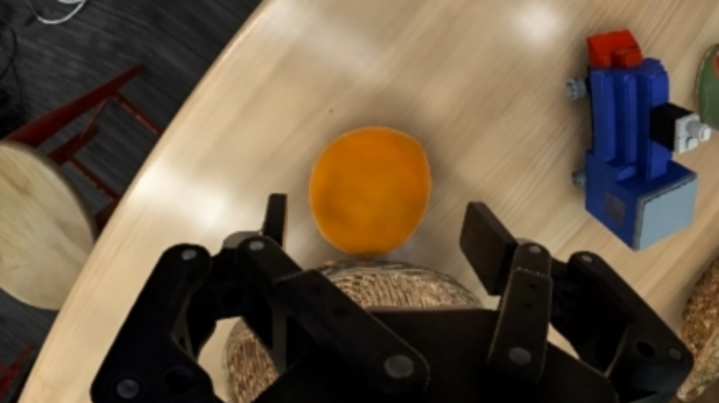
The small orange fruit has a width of 5.3 centimeters.
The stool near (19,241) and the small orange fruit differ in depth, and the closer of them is the small orange fruit.
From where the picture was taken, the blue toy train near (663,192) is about 15.1 centimeters away.
